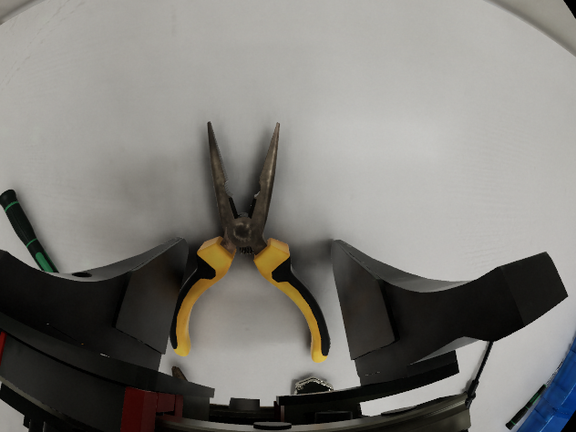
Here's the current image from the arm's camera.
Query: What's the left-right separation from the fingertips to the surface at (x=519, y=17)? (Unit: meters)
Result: 0.24 m right to line up with the surface at (x=519, y=17).
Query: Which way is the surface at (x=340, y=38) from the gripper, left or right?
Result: I'm going with right.
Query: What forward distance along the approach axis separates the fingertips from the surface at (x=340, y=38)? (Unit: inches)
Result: Looks like 3 in.
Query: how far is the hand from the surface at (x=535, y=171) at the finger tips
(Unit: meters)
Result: 0.24 m away.
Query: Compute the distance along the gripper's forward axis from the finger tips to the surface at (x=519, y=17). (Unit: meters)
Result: 0.12 m from the fingertips.
